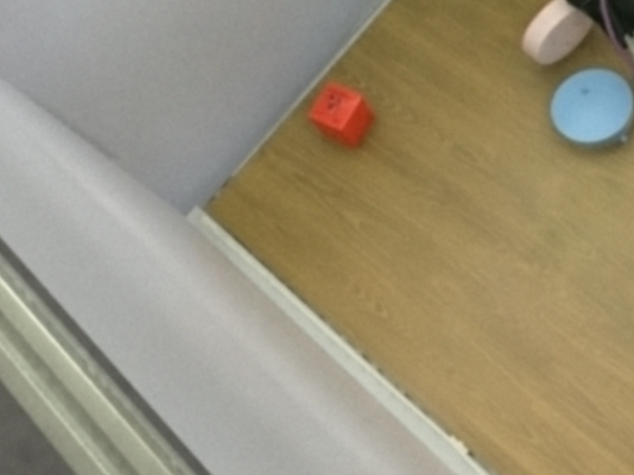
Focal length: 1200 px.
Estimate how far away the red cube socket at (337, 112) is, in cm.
172.6
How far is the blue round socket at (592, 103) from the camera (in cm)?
164.1
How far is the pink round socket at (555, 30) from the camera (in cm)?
153.2
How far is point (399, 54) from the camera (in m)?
1.754
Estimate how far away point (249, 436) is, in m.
0.628
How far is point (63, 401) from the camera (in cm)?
50.5
